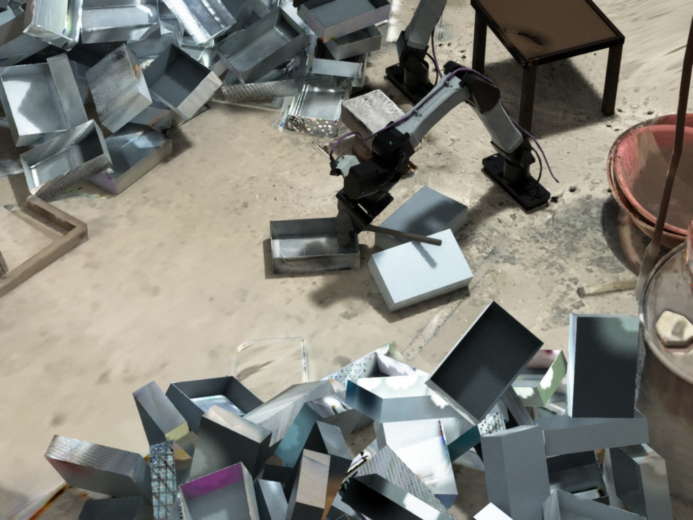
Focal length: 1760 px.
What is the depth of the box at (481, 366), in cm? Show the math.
True size ~ 21.2 cm
Opposite edges: (450, 405), (518, 321)
Size in pixels = sqrt((518 - 450)**2 + (405 - 321)**2) = 108 px
Depth = focal length * true size / size in pixels = 1760 * 21.2 / 108 = 345.5 cm
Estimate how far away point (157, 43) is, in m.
4.424
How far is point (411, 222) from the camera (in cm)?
410.1
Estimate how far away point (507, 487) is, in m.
3.262
